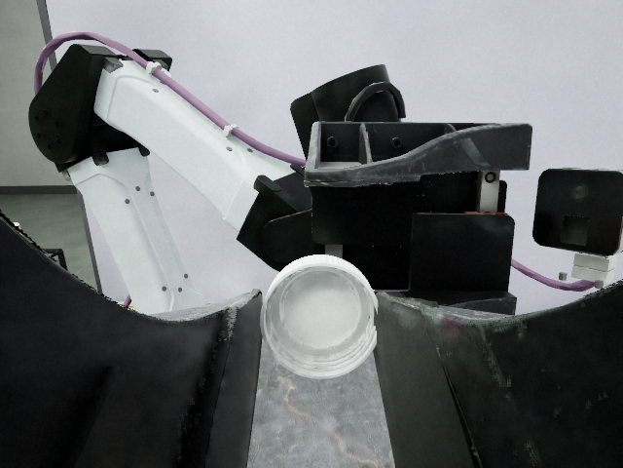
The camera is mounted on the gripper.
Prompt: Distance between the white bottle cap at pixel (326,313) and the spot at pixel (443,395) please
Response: 6 cm

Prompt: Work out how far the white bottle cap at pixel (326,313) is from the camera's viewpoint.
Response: 12 cm

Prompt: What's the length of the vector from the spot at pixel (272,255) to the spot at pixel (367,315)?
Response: 21 cm

